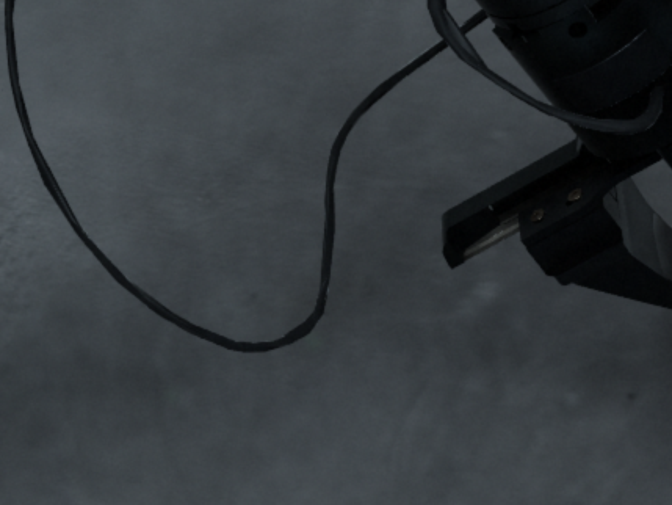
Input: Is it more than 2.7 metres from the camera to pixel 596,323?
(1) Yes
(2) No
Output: 2
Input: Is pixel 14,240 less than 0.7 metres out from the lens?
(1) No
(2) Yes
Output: 1
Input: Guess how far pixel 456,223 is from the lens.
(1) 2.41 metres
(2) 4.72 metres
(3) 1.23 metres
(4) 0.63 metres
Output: 3
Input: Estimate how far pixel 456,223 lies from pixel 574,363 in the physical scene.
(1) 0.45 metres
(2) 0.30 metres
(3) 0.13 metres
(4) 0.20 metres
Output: 3
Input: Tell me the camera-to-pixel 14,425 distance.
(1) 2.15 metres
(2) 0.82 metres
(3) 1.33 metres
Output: 3
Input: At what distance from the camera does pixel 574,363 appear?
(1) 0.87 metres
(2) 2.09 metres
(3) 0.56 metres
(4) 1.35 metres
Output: 4
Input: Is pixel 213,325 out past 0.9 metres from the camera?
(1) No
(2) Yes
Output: 2
